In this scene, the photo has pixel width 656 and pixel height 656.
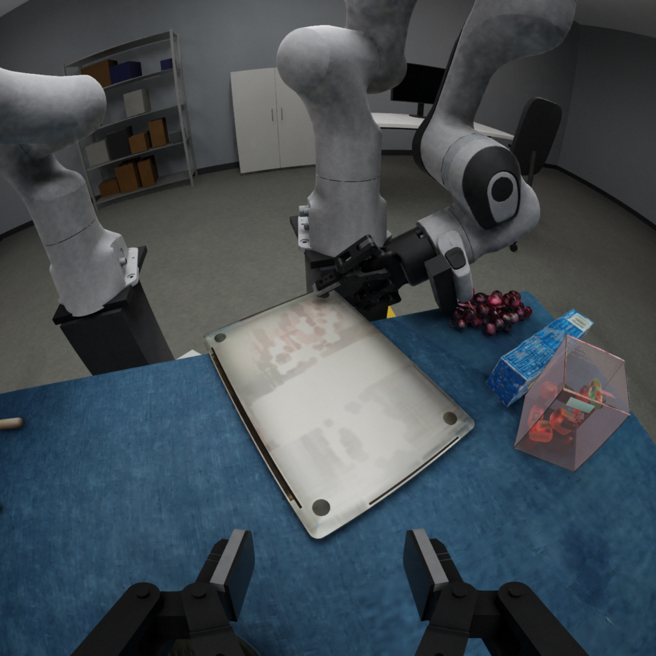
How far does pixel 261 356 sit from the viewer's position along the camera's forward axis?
0.392 meters

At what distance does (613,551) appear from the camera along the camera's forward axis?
0.626 ft

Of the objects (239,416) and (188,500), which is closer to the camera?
(188,500)

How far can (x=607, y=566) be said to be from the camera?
0.598 ft

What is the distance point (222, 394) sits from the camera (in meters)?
0.365

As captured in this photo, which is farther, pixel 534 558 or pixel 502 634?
pixel 534 558

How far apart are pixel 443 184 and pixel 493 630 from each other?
436 millimetres

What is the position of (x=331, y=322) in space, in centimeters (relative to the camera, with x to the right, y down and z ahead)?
(0.5, -0.7, 43.5)

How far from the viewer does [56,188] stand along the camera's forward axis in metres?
0.338

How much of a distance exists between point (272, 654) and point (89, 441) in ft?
1.008

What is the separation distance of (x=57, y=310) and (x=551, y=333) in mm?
817

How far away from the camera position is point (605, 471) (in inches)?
10.30

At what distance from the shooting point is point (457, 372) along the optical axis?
385mm

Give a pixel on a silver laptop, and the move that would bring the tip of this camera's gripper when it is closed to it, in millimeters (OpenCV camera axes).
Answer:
[285,384], offset (-49, -31, 244)

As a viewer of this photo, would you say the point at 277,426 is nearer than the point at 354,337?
Yes

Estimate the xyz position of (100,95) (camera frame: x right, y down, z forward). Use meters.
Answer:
(-0.318, -0.325, 0.294)

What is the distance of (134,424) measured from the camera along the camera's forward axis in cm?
32.8

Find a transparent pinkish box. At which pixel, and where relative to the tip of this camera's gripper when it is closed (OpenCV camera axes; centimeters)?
(590, 374), offset (24.8, -5.1, 11.9)

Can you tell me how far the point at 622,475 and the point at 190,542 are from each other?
1.601 feet
